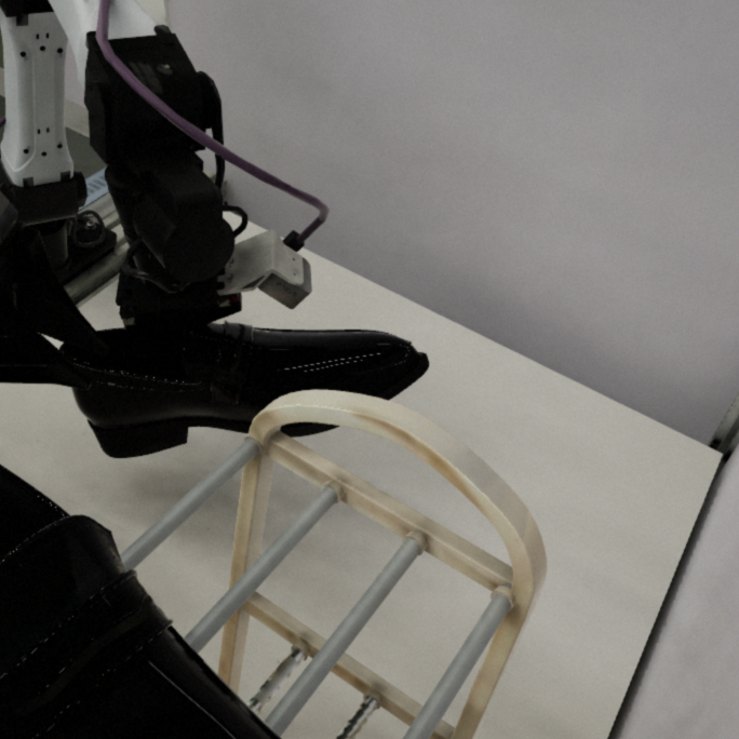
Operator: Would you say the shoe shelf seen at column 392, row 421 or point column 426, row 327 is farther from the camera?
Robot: point column 426, row 327
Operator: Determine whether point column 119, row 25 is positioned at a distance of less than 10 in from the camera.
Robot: no
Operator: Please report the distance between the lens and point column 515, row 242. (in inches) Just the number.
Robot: 47.2
